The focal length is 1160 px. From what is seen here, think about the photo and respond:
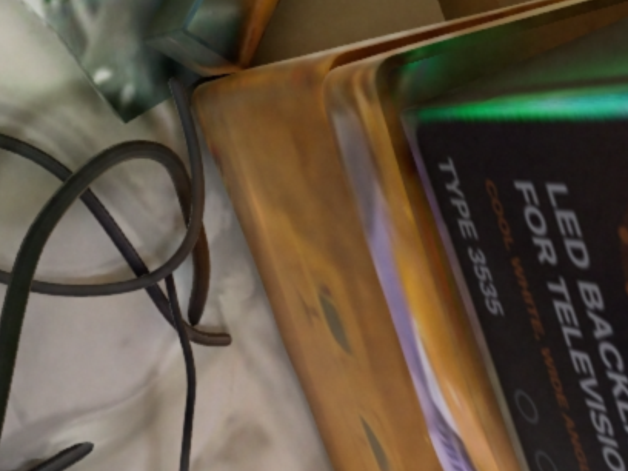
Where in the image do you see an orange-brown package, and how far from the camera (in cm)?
(439, 325), 18.5 cm

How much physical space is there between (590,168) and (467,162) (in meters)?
0.028

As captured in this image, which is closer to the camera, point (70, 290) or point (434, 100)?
point (434, 100)

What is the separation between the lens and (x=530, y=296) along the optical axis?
0.165 meters

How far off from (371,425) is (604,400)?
0.307ft

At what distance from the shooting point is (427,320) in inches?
7.40

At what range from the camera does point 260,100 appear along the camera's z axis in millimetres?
226

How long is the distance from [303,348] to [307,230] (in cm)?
4.3

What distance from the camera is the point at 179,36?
0.243 metres

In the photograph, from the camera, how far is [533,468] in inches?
7.33

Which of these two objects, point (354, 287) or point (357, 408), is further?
point (357, 408)

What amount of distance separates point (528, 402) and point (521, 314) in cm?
1.7

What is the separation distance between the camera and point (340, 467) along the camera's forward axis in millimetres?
280

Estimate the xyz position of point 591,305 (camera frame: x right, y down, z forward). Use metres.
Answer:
(0.037, 0.009, 0.151)

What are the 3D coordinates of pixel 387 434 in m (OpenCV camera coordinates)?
(0.015, 0.041, 0.239)

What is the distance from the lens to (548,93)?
0.146 meters

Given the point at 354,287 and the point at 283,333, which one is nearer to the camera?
the point at 354,287

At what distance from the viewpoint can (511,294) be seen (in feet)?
0.555
